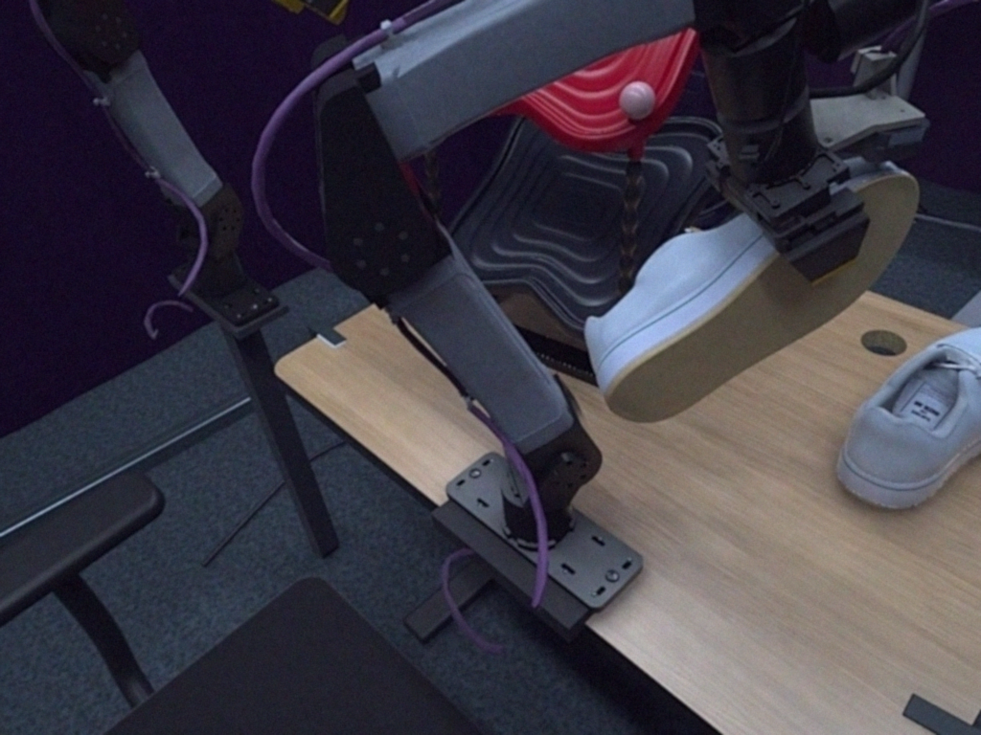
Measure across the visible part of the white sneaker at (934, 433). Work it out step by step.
Actual span ≈ 11.3 cm
Edge pixels: (886, 379), (963, 465)
Span in pixels = √((963 - 886)² + (465 - 379)²) = 115 px
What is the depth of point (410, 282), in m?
0.460
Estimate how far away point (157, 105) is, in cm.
89.0
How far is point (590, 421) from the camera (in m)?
0.835
